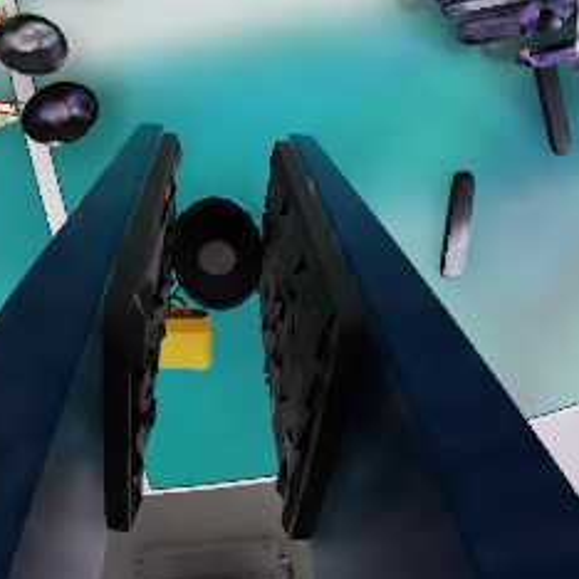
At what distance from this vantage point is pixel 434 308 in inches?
1.73

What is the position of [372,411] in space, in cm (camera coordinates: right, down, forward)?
(0.6, 0.8, 4.0)

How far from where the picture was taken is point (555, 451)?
1.230 meters

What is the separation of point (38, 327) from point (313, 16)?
0.355 feet

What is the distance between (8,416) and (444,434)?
0.022m

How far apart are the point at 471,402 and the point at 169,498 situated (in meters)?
0.674

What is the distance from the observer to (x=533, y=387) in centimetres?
17.7

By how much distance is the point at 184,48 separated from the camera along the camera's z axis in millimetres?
122

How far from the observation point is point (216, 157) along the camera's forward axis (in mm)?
134

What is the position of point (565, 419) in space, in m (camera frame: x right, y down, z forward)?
(0.575, 0.291, 1.189)

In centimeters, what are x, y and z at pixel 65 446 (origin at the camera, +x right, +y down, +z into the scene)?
(-1.2, 0.9, 3.1)

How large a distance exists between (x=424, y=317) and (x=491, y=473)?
1.5 cm

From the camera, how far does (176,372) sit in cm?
15.9

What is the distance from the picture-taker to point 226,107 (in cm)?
12.9

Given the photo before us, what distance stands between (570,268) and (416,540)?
14.9cm

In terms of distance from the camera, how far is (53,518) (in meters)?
0.028

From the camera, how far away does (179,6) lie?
0.118 metres
